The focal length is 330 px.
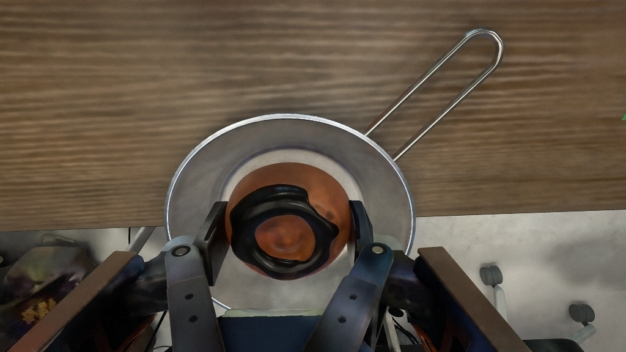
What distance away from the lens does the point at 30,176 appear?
0.194m

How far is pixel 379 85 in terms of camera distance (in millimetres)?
175

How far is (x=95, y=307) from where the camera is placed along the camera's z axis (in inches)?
4.00

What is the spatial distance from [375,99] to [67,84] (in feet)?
0.525

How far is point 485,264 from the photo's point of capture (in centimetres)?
111.8

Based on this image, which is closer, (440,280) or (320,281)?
(440,280)

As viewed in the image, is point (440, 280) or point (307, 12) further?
point (307, 12)

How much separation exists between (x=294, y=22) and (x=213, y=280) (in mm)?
125

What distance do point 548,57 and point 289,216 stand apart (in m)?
0.154

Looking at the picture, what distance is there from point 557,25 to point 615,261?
4.442 feet

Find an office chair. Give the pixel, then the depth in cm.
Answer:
(585, 313), 114.5 cm

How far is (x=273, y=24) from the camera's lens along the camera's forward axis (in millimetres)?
163

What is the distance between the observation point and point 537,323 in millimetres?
1234

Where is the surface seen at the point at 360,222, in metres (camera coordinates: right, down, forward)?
(0.021, 0.020, 0.146)

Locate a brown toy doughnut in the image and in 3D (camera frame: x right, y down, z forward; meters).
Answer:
(290, 238), at (-0.011, 0.029, 0.159)

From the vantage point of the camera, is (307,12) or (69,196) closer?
(307,12)

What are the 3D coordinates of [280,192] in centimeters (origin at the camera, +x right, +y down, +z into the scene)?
(-1.4, 0.7, 14.3)

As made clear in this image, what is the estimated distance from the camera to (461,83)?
0.175 meters

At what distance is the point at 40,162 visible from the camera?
0.625ft
